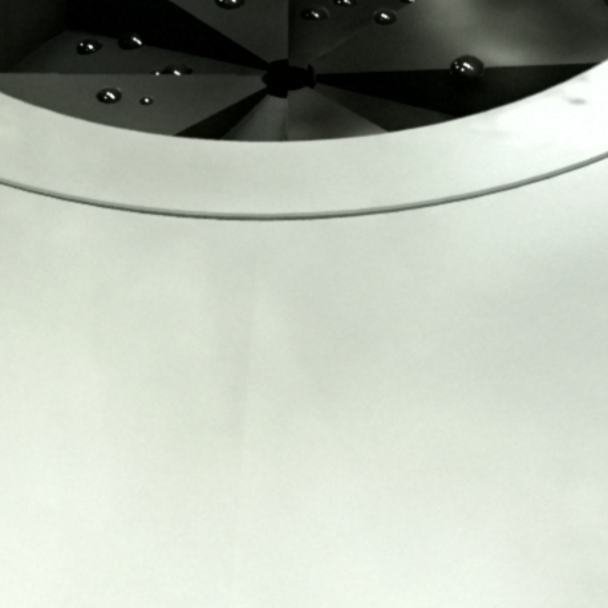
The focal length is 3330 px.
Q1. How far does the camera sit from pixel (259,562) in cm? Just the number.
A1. 26.4

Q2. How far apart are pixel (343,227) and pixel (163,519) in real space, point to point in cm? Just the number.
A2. 4.2

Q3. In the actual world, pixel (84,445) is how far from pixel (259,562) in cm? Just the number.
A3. 2.0

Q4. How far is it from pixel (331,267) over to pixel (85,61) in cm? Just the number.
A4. 9.1

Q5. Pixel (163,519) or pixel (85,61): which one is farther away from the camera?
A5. pixel (85,61)

